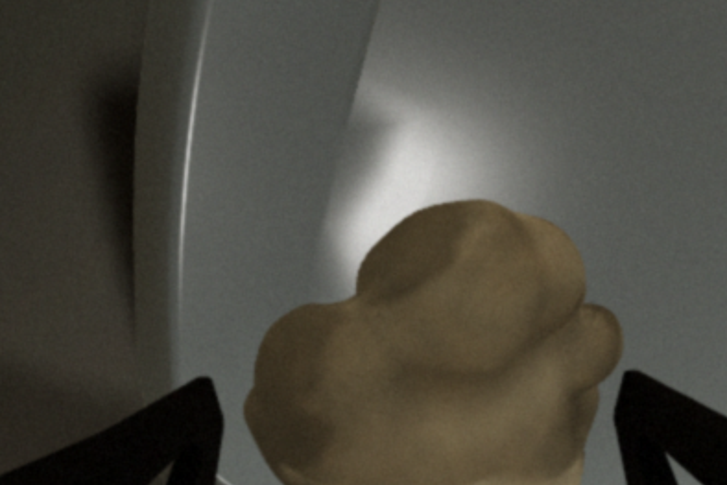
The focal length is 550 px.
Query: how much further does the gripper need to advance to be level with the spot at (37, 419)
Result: Approximately 0.015 meters.
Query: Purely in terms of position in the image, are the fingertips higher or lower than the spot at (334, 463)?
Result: Higher.
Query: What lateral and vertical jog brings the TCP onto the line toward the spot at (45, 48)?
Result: 0.078 meters to the left, 0.078 meters up.
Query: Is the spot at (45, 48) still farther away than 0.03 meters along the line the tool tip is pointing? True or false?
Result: False.
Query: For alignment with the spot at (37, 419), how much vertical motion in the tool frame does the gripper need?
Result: 0.028 meters down.
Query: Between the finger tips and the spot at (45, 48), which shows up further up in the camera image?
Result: The spot at (45, 48).
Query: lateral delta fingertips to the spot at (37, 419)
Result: 0.122 meters to the left.
